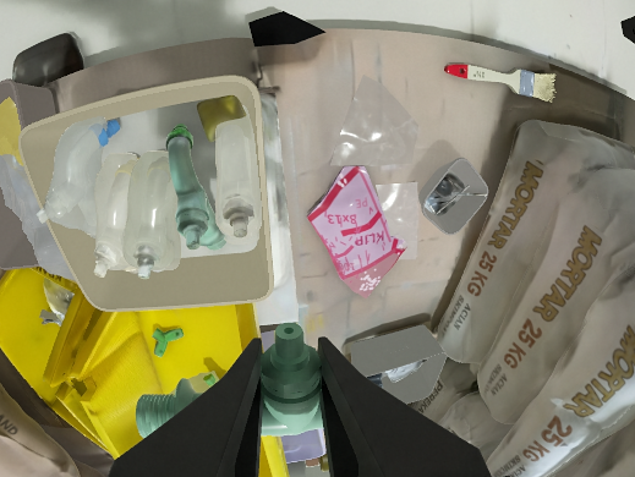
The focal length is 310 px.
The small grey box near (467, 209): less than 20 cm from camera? no
